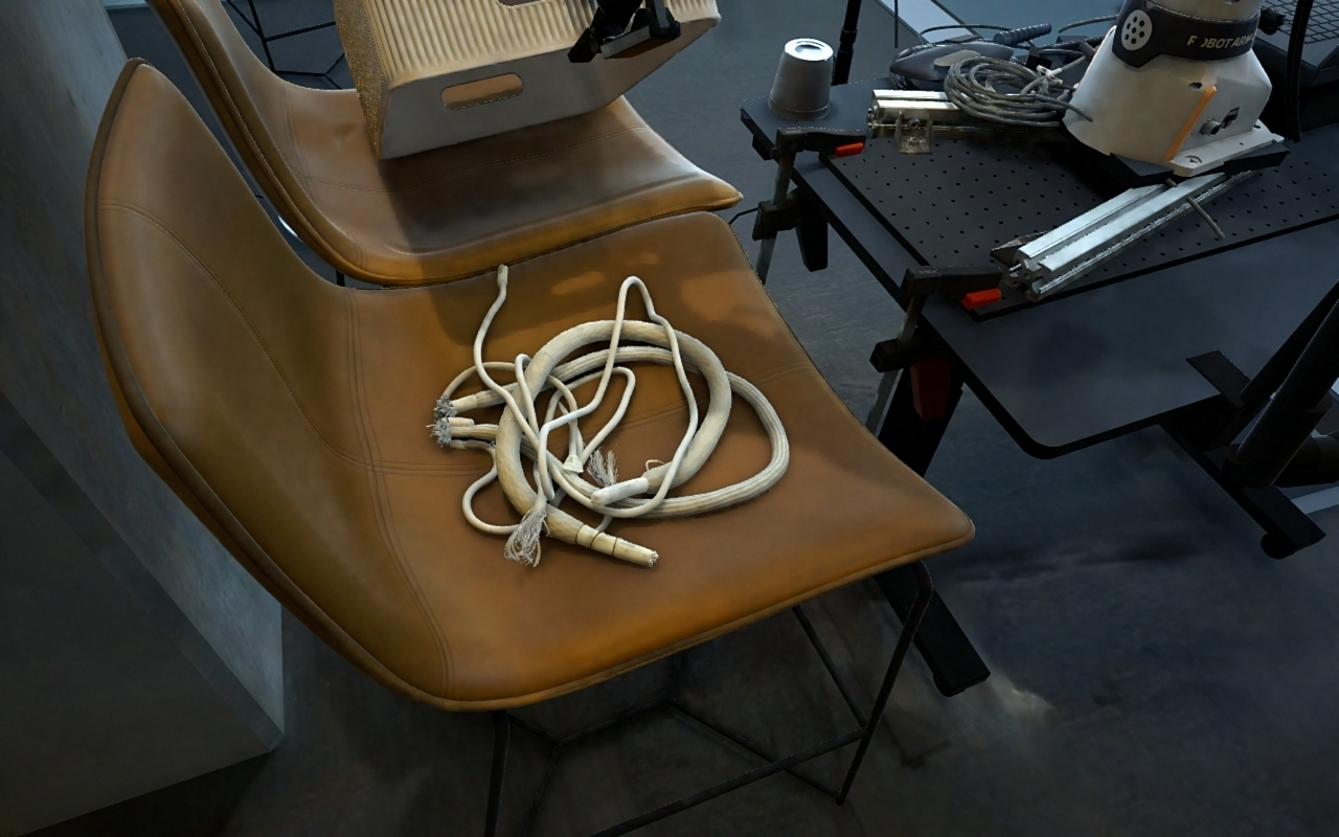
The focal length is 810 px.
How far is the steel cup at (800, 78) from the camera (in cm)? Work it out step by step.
True size ≈ 9.4 cm
Endpoints: (797, 121), (803, 39)
Apparent size = √((803 − 797)² + (121 − 39)²) = 82 px
Depth = focal length × true size ÷ apparent size = 810 × 9.4 ÷ 82 = 92.9 cm
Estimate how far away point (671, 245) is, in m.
0.821
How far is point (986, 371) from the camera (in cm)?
72.1
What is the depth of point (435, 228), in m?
0.858
